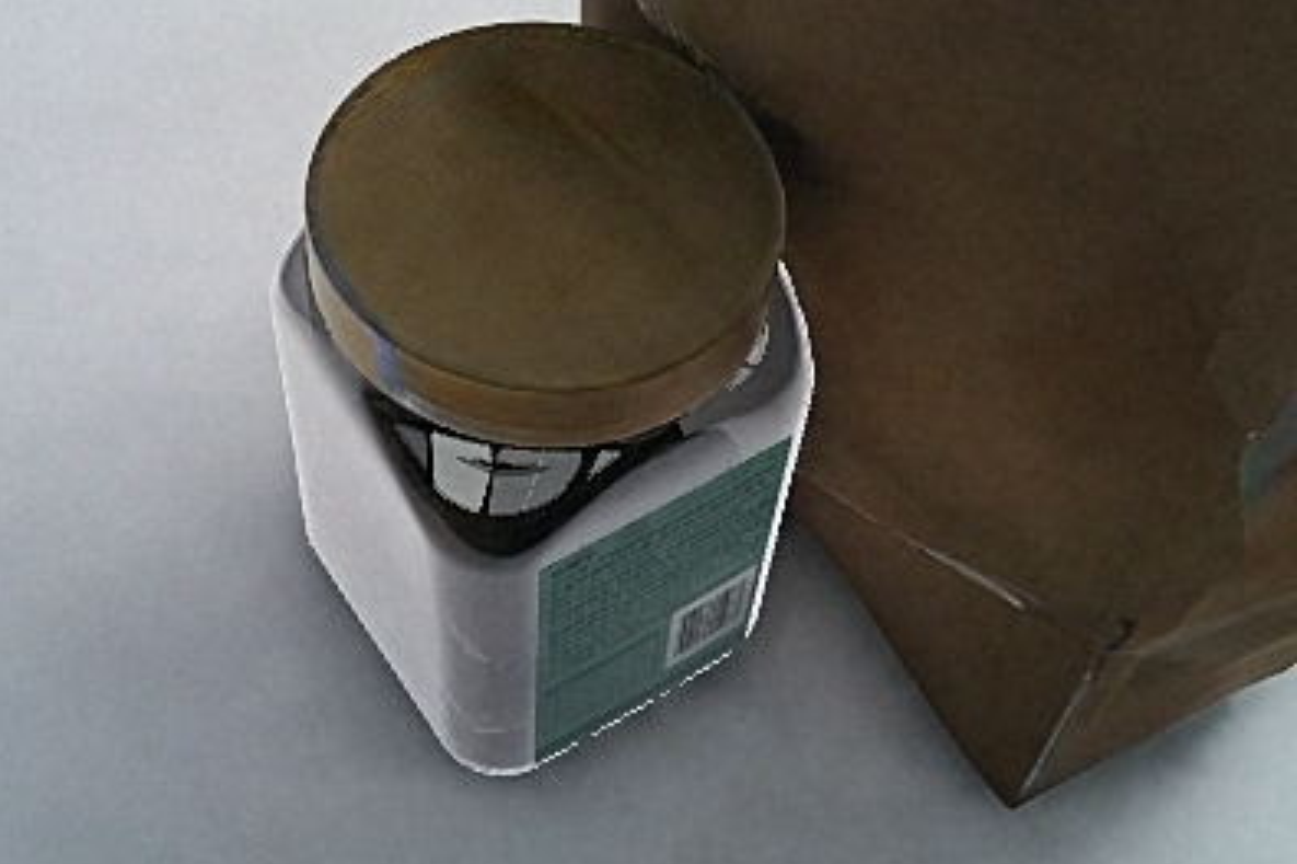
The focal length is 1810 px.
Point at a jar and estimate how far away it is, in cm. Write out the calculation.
Position in the image: (507, 678)
Endpoints: (302, 491), (777, 530)
Span in the image = sqrt((777 - 302)^2 + (530 - 491)^2) = 477 px
Actual span: about 11.0 cm
Depth = focal length * actual span / span in the image = 1810 * 11.0 / 477 = 41.7 cm
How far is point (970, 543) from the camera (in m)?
0.401
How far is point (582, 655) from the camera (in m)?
0.392
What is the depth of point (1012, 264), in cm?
34.3
